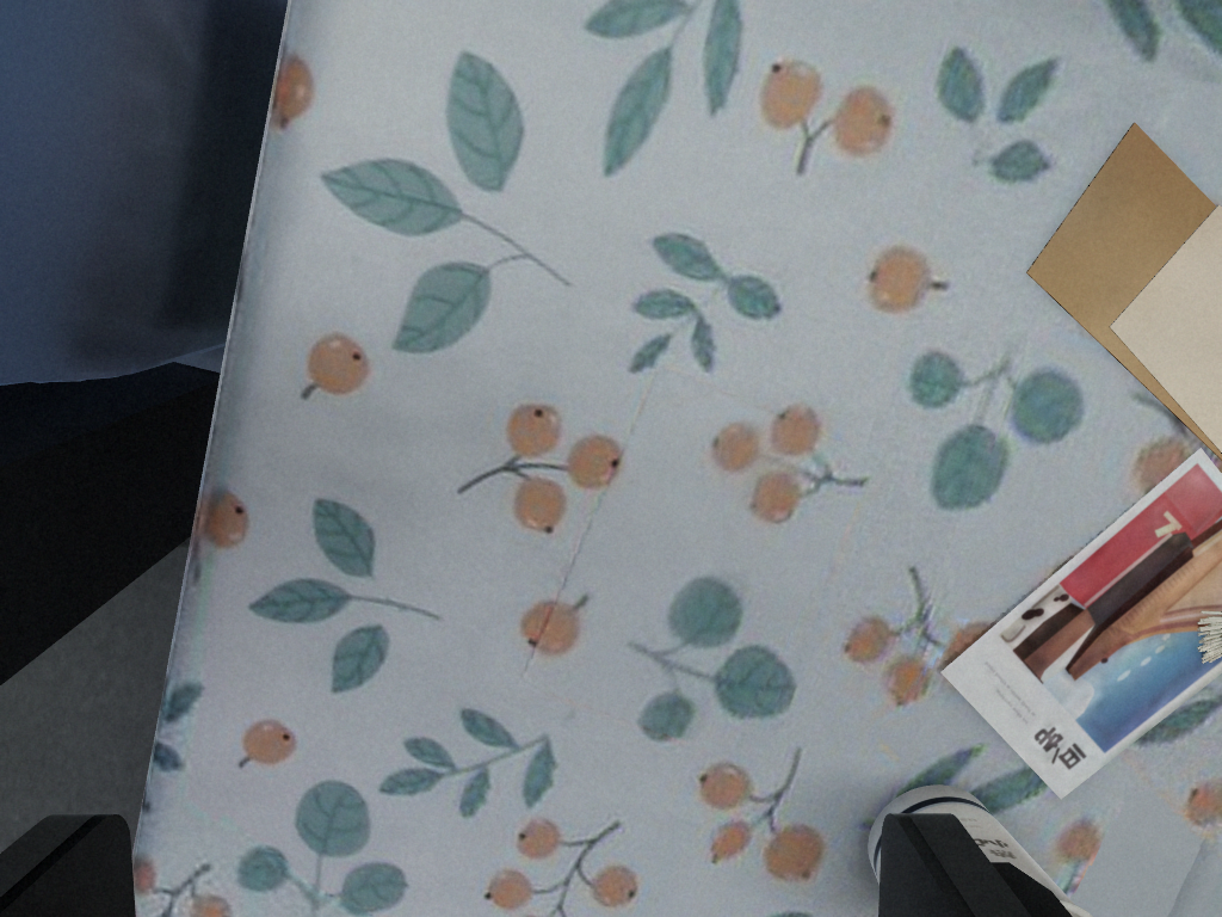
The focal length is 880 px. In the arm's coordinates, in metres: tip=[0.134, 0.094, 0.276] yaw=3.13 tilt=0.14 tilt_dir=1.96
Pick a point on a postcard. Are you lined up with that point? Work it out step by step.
Postcard: pixel (1117, 619)
Going straight down, the gripper lands at: (546, 432)
Gap right in the image ≈ 0.243 m
Gap up in the image ≈ -0.084 m
Image right, in the arm's axes = (cos(yaw), sin(yaw)) = (cos(3.13), sin(3.13)) = (-1.000, 0.012)
Image up, in the arm's axes = (-sin(yaw), cos(yaw)) = (-0.012, -1.000)
Move = gap right × image right + gap up × image up = 0.243 × (-1.000, 0.012) + (-0.084) × (-0.012, -1.000) = (-0.242, 0.087) m
Target = tip + move = (0.134, 0.094) + (-0.242, 0.087) = (-0.108, 0.181) m
Length of the move = √((-0.242)² + 0.087²) = 0.257 m
Lined up (within 0.02 m)? 0.257 ≥ 0.02, so no
